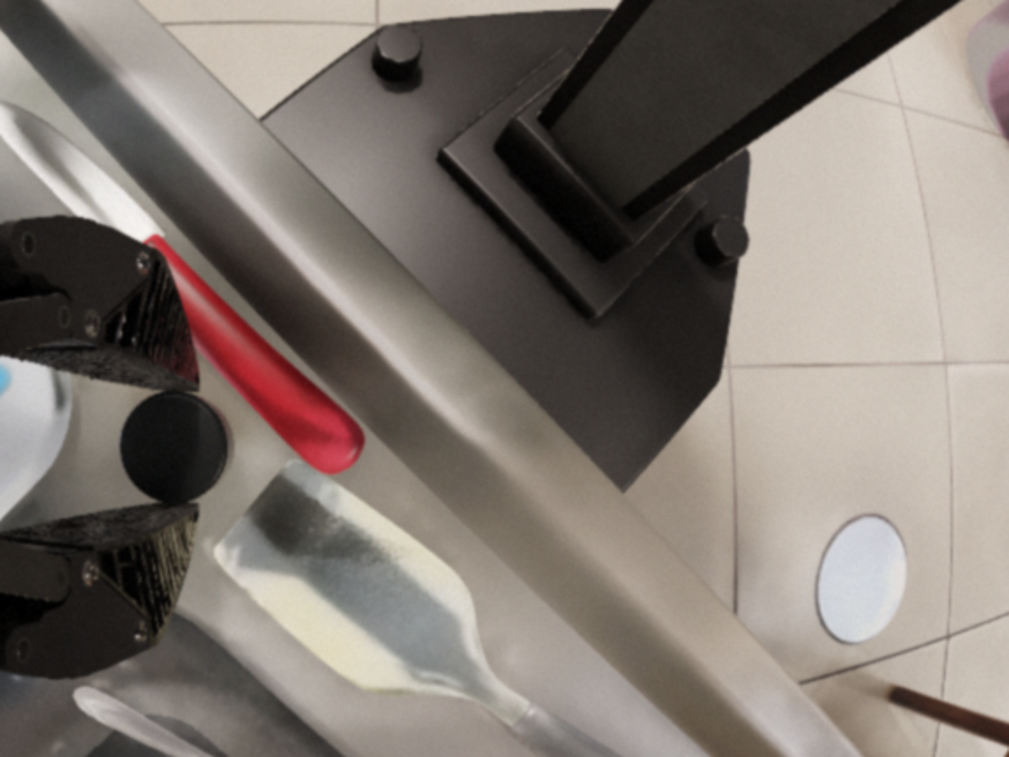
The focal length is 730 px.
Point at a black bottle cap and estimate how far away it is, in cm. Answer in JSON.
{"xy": [157, 433], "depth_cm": 18.4}
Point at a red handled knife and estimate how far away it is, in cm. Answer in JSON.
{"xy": [36, 138], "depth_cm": 20.9}
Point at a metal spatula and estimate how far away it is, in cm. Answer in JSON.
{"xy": [413, 634], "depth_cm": 21.2}
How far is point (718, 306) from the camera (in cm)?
81.9
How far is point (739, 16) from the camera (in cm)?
40.1
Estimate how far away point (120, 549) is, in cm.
13.3
